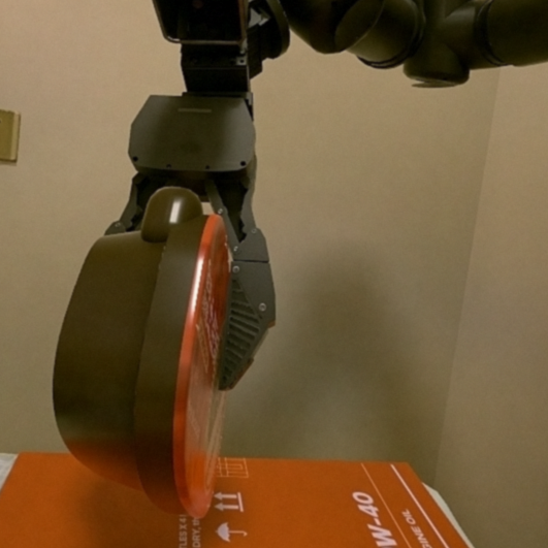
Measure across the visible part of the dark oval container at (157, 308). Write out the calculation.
Physical size ≈ 13.0 cm
Edges: (127, 485), (163, 187)
Size in the image = √((163 − 127)² + (485 − 187)²) = 300 px
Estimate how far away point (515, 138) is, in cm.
101.5
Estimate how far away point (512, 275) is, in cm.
104.6
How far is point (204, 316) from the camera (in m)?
0.21
